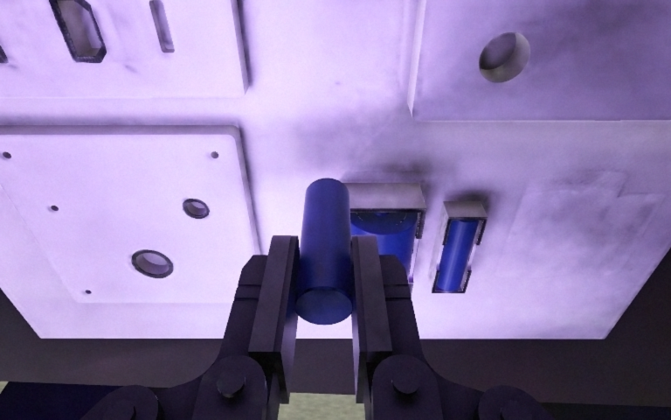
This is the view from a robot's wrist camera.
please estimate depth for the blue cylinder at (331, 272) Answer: The depth is 10.3 cm.
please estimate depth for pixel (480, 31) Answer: The depth is 13.4 cm.
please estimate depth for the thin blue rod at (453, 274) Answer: The depth is 20.8 cm.
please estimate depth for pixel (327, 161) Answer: The depth is 18.2 cm.
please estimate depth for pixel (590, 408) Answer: The depth is 37.0 cm.
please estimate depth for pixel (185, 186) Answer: The depth is 18.1 cm.
